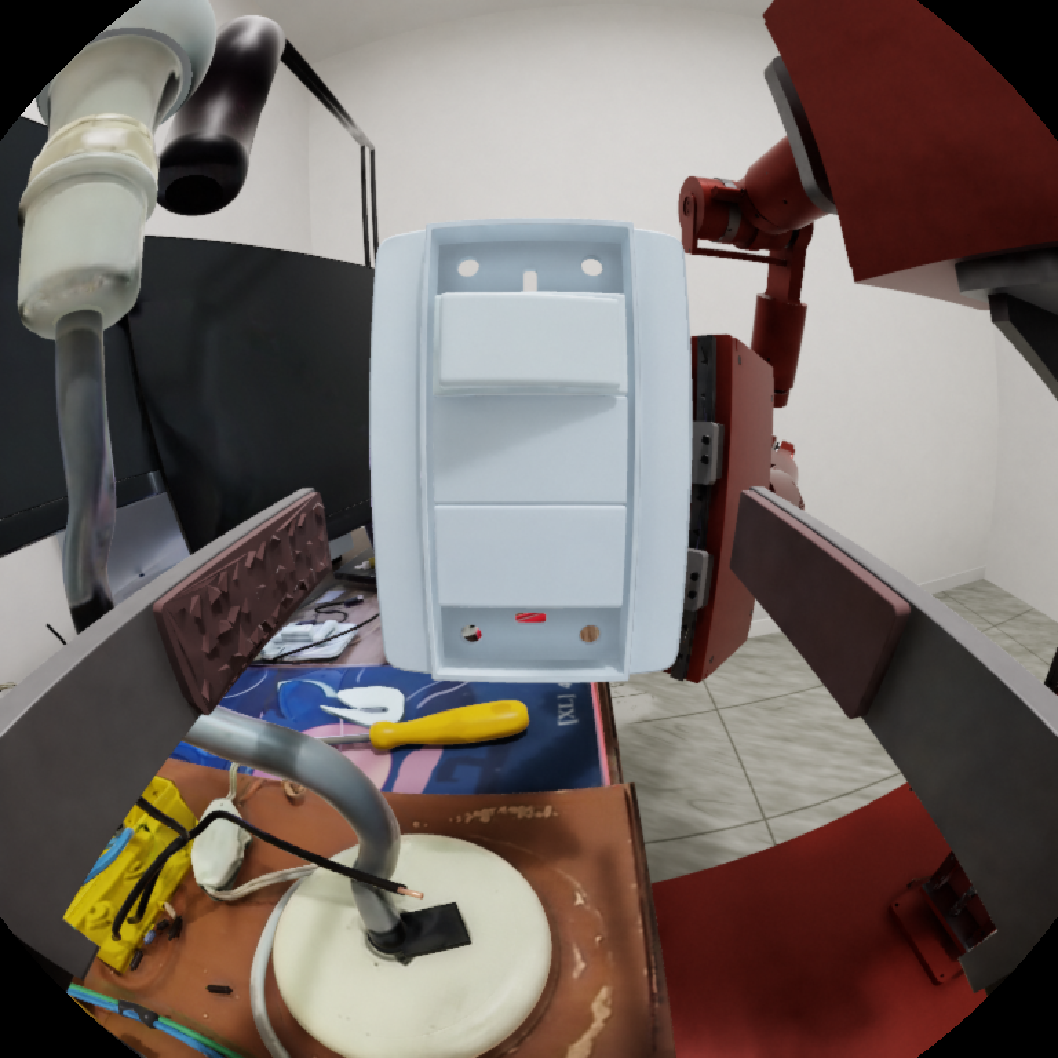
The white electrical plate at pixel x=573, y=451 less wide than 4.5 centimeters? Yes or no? No
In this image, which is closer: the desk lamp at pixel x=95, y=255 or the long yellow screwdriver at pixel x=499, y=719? The desk lamp
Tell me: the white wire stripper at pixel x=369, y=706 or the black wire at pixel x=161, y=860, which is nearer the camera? The black wire
